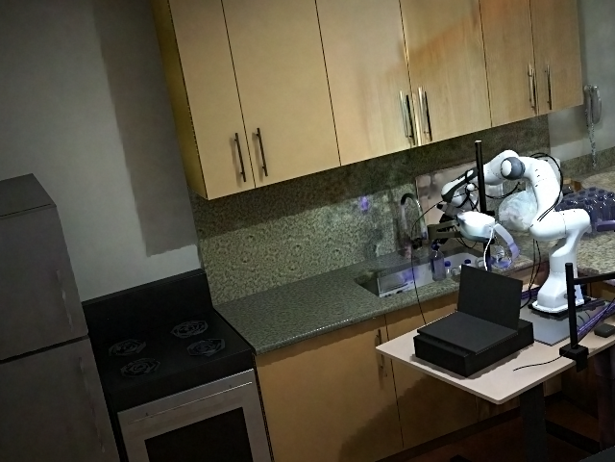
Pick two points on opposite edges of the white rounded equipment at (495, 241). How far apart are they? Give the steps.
Actual span ≈ 30.2 cm
Opposite edges: (464, 211), (514, 260)
Span in the image = √((514 - 464)² + (260 - 211)²) = 70 px
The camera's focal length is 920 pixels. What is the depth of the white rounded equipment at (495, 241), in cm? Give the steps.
Distance = focal length · actual span / span in the image = 920 · 30.2 / 70 = 396.9 cm
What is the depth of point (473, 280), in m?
3.72
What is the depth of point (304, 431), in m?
4.08
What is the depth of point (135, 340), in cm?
412.6
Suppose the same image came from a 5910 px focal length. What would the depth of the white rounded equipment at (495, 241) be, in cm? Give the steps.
Distance = focal length · actual span / span in the image = 5910 · 30.2 / 70 = 2549.7 cm
